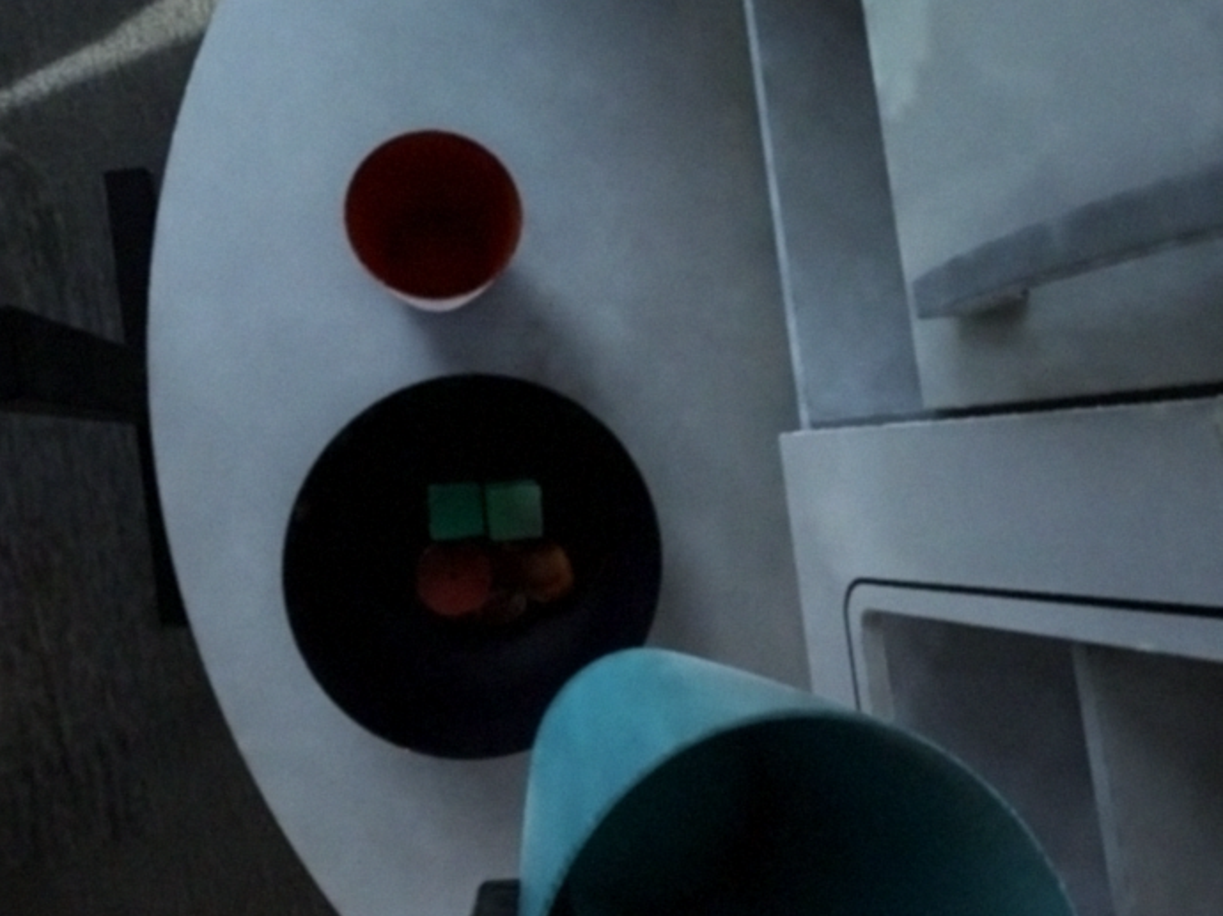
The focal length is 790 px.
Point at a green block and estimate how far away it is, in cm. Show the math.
Location: (523, 514)
Edges: (512, 482), (515, 538)
Size in pixels = sqrt((515 - 512)**2 + (538 - 482)**2) = 56 px
Real size ~ 2.8 cm
Distance = focal length * real size / size in pixels = 790 * 2.8 / 56 = 39.5 cm
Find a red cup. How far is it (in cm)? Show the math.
Location: (444, 194)
Edges: (370, 152), (496, 277)
Size in pixels = sqrt((496 - 370)**2 + (277 - 152)**2) = 177 px
Real size ~ 8.8 cm
Distance = focal length * real size / size in pixels = 790 * 8.8 / 177 = 39.3 cm
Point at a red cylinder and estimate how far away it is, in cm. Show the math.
Location: (470, 562)
Edges: (414, 576), (490, 576)
Size in pixels = 490 - 414 = 76 px
Real size ~ 3.8 cm
Distance = focal length * real size / size in pixels = 790 * 3.8 / 76 = 39.5 cm
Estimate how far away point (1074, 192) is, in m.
0.20
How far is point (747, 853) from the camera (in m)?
0.18
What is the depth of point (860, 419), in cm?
32.1
